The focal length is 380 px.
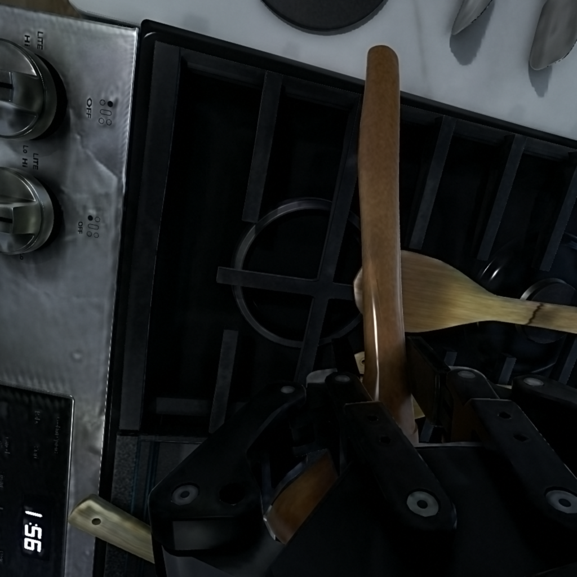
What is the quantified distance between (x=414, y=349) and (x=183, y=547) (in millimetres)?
109

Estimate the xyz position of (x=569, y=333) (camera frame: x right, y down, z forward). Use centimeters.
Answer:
(24.7, 4.0, 33.1)

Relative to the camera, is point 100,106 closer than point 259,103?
Yes

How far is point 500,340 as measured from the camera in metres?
0.360

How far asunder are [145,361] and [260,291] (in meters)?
0.102

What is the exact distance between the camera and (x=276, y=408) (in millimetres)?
109

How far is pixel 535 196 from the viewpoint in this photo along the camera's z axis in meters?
0.337

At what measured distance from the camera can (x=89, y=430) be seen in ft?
0.946

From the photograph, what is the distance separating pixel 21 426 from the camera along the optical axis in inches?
11.46

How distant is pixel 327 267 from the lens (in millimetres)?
263

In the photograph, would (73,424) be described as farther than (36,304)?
Yes

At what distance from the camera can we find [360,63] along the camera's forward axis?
0.260m

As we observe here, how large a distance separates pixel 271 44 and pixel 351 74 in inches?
2.26

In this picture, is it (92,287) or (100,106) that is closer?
(100,106)

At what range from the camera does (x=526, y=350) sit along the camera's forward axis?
0.368m

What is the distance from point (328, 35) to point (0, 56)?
195 mm

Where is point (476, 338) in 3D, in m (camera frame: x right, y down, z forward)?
(0.180, 0.048, 0.361)
